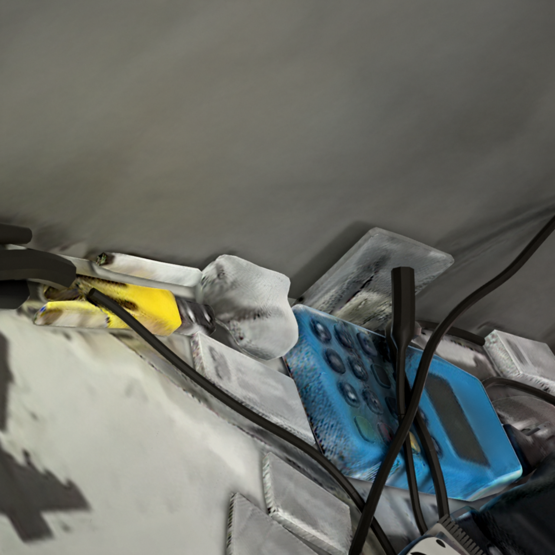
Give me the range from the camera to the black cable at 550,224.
About 73.1 cm from the camera.
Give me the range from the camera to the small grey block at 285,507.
About 60.1 cm from the camera.
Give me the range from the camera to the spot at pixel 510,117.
About 67.1 cm from the camera.
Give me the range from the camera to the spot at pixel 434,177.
About 68.2 cm from the camera.
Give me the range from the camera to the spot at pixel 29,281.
About 58.5 cm from the camera.
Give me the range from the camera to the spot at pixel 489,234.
About 73.9 cm from the camera.
